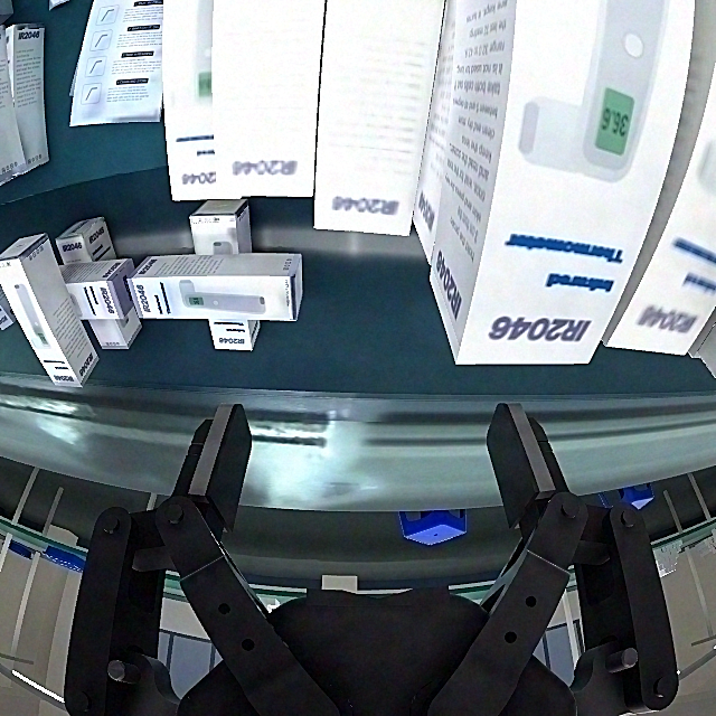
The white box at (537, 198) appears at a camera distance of 69mm.
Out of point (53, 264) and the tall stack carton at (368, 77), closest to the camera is the tall stack carton at (368, 77).
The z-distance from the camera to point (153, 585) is 78mm.
